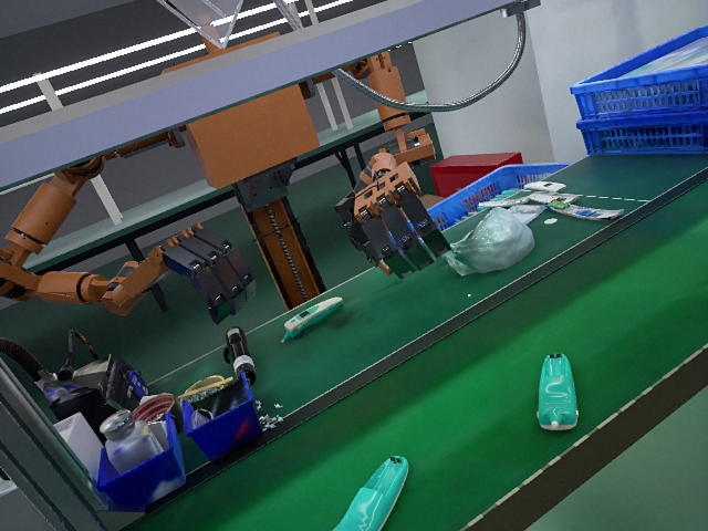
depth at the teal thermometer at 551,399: 57.0 cm.
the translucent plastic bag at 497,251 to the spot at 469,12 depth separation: 57.3 cm.
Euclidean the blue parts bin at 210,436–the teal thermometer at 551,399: 45.7 cm.
